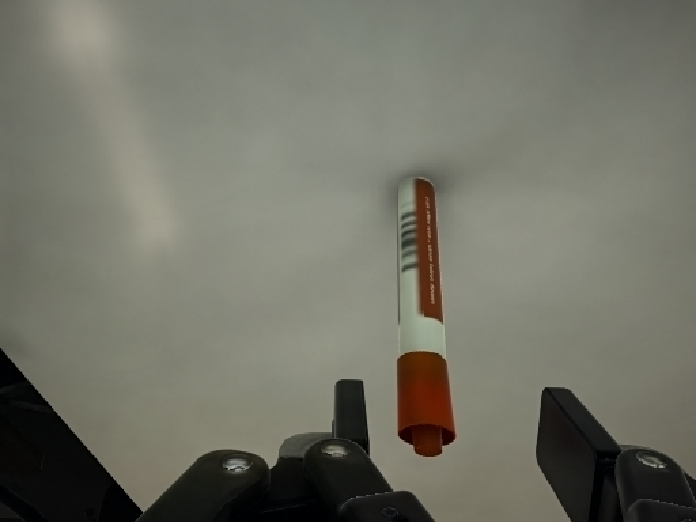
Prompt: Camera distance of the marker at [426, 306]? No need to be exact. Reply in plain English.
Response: Relative to the camera, the marker at [426, 306] sits at a depth of 23 cm.

